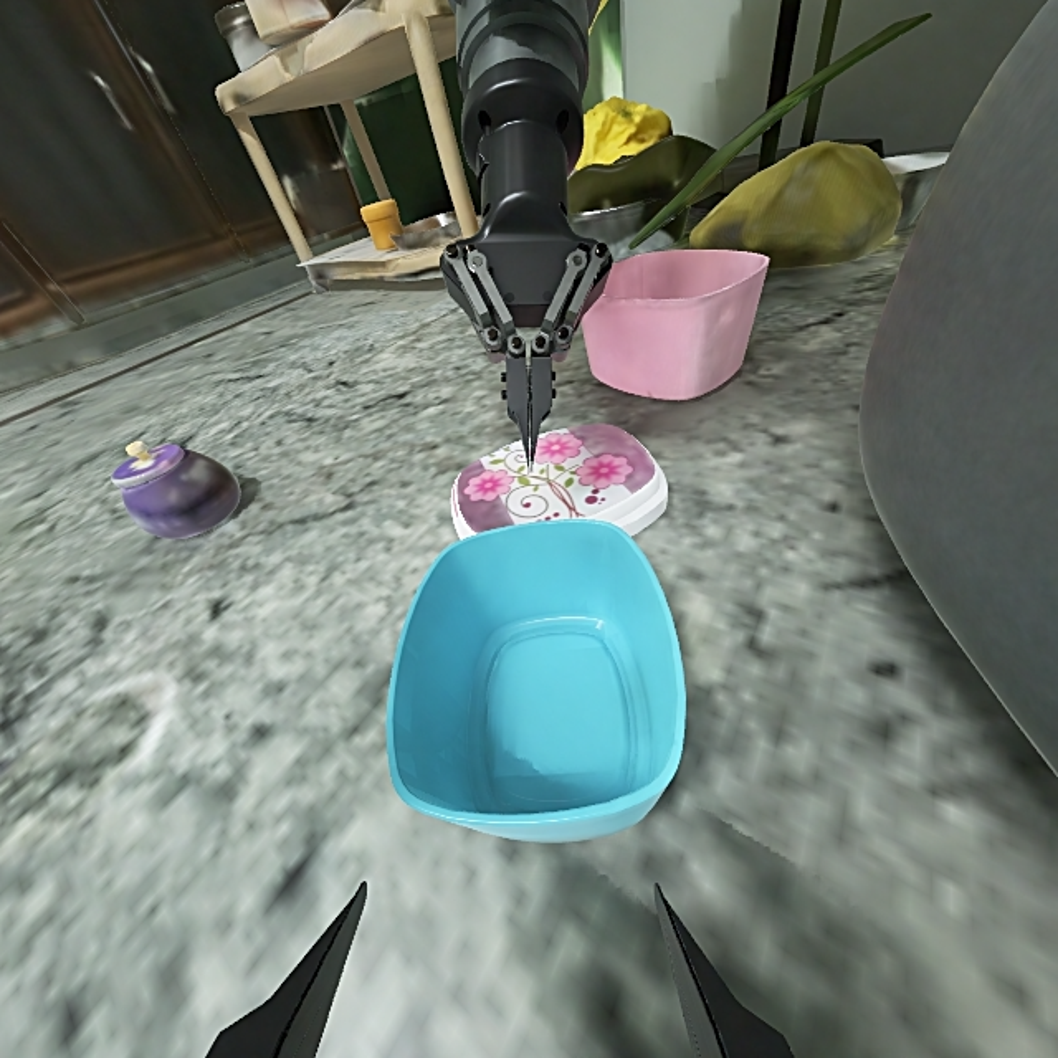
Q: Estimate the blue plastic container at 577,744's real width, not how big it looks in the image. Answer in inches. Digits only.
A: 4.5
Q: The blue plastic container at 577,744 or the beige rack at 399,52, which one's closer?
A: blue plastic container
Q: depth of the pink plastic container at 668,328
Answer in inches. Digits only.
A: 14.7
